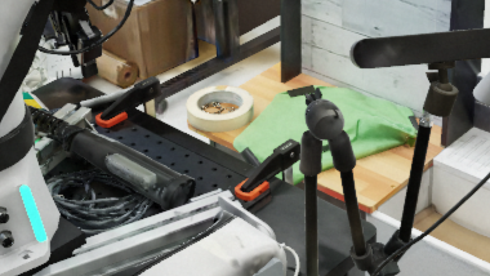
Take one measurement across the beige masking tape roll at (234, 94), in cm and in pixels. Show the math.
Physical size ≈ 11.2 cm
Edges: (187, 108), (254, 108)
Apparent size = 254 − 187 = 67 px
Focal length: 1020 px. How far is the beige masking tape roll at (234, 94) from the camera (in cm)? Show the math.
Distance from the camera = focal length × physical size / apparent size = 1020 × 11.2 / 67 = 170.5 cm
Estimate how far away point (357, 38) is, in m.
1.721
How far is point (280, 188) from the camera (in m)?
1.274
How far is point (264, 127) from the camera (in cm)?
167.8
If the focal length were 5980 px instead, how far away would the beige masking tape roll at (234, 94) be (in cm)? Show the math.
Distance from the camera = focal length × physical size / apparent size = 5980 × 11.2 / 67 = 999.6 cm
